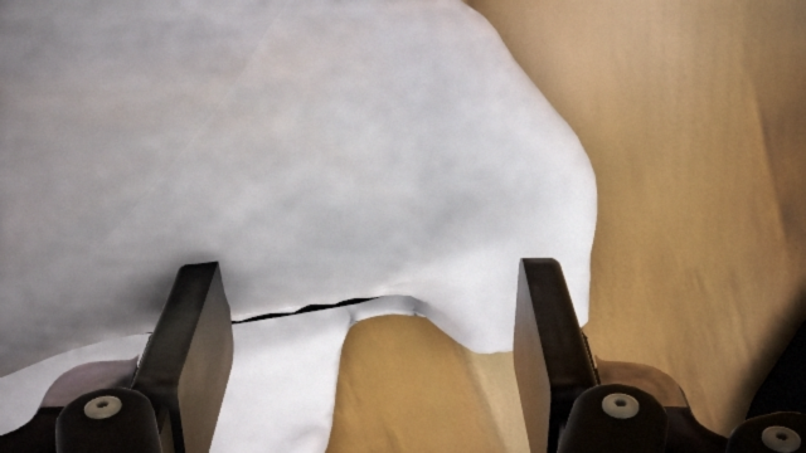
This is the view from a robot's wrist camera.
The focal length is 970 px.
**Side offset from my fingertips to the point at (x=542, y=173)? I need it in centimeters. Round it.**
right by 3

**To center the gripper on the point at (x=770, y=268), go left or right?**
right

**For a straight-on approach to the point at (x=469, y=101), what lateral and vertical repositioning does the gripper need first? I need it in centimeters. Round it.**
right by 2 / up by 3

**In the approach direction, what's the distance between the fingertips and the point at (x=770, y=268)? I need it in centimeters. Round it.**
6

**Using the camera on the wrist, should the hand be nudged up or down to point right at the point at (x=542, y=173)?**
up

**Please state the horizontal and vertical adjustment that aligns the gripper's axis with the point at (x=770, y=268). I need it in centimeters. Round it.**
right by 9 / down by 3

